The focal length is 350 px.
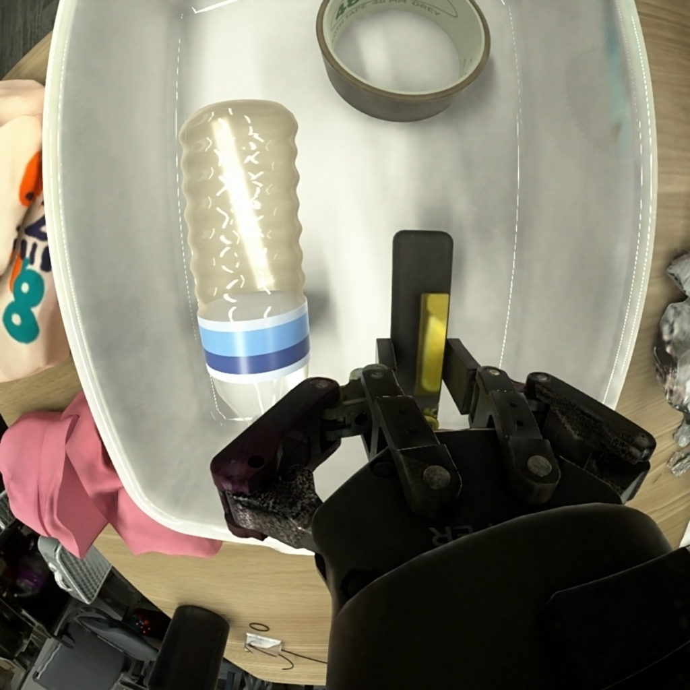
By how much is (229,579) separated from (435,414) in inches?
14.98

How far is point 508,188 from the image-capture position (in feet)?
0.613

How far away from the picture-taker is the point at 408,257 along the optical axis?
0.145 metres

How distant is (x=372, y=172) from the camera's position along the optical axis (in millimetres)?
189

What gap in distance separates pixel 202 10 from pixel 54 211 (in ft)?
0.562

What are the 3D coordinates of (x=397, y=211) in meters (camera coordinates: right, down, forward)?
(0.031, -0.079, 0.197)

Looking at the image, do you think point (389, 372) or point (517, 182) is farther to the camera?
point (517, 182)

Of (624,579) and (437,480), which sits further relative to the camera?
(437,480)

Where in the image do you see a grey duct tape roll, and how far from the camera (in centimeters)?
(469,17), 11.7 centimeters

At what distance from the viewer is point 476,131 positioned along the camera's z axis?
0.175 m

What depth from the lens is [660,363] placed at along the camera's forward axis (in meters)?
0.212

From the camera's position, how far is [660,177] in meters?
0.170

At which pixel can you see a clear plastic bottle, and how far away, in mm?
(263, 171), 141 mm

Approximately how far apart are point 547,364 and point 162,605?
67.2 centimetres

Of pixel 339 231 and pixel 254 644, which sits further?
pixel 254 644

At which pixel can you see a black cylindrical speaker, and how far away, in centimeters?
(188, 631), 36.3 centimeters

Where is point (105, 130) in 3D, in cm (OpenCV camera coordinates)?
(-12.0, -10.7, 12.4)

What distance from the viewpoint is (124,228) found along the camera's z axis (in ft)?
0.507

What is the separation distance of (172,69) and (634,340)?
30.1 cm

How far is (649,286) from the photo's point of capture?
20.3 centimetres
